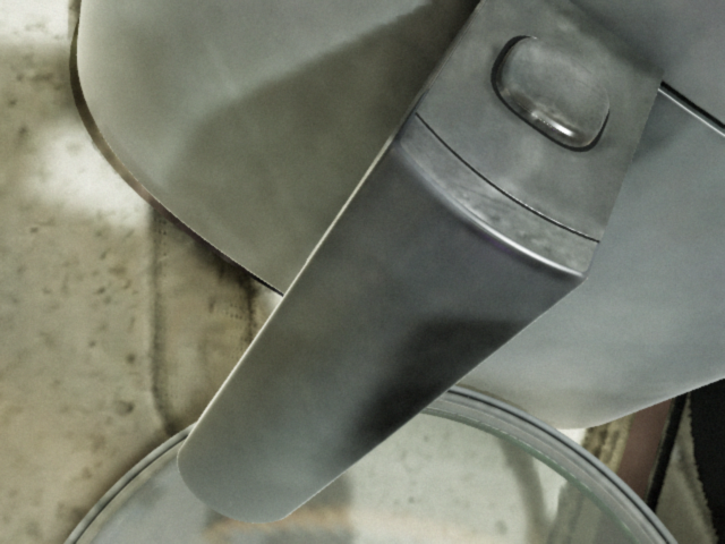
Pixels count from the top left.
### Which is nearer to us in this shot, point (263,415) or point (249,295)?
point (263,415)

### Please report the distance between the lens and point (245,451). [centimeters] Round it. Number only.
16

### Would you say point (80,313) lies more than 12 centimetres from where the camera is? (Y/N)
Y

